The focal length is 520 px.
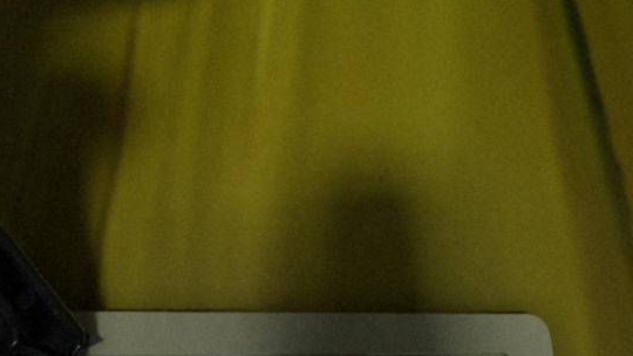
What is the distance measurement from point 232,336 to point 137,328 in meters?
0.021

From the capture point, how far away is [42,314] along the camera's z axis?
10.3cm

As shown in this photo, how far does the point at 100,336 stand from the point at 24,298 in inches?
0.79

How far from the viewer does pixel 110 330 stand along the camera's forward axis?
0.112 meters

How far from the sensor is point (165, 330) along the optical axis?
112 mm

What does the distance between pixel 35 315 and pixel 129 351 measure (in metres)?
0.020

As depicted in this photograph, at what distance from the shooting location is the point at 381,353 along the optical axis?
0.108 m

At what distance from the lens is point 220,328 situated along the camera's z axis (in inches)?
4.38

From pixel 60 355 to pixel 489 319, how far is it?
0.290 ft

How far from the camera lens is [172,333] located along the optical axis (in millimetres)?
111

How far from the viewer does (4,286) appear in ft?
0.322

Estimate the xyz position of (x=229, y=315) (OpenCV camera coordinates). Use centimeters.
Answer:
(-1.9, 2.9, 11.2)

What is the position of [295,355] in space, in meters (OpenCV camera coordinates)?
(-0.004, 0.038, 0.111)

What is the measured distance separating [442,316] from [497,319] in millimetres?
12

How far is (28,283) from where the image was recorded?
100mm

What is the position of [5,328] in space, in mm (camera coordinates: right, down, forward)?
(-59, 28, 99)

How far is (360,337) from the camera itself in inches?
4.31
